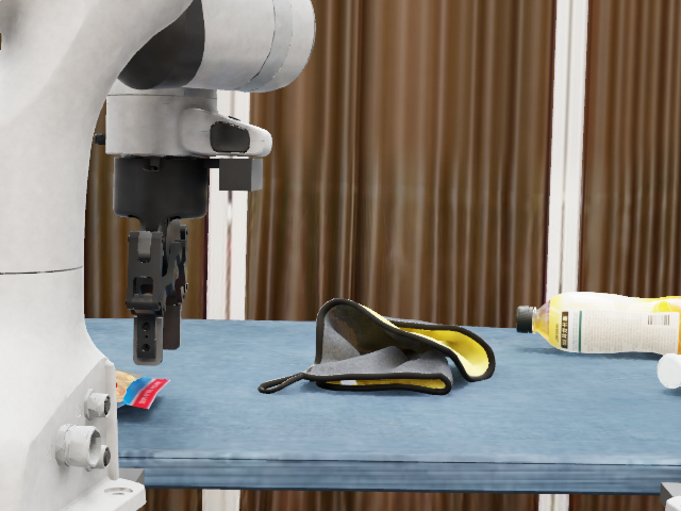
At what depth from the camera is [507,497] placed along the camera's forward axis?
2.111 m

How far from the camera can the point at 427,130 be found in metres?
2.047

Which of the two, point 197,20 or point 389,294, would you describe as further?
point 389,294

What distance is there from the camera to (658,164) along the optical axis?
6.594 feet

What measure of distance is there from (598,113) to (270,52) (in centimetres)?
111.7

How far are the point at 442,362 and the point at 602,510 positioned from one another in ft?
3.022

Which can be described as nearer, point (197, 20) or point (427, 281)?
point (197, 20)

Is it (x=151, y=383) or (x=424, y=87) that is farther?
(x=424, y=87)

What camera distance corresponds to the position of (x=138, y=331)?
42.24 inches

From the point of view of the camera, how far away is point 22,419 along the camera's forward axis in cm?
73.0

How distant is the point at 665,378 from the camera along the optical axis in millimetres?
1274

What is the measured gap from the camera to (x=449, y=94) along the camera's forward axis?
80.60 inches

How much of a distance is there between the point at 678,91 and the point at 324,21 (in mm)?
516

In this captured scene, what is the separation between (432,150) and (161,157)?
100.2cm

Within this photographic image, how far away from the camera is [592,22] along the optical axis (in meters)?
2.045

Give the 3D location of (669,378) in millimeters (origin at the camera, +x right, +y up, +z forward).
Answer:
(300, -112, 1271)

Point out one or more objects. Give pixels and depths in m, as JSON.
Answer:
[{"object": "drink bottle", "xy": [592, 327], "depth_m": 1.478}]

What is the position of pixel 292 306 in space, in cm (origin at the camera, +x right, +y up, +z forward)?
(-7.1, -7.4, 204.0)
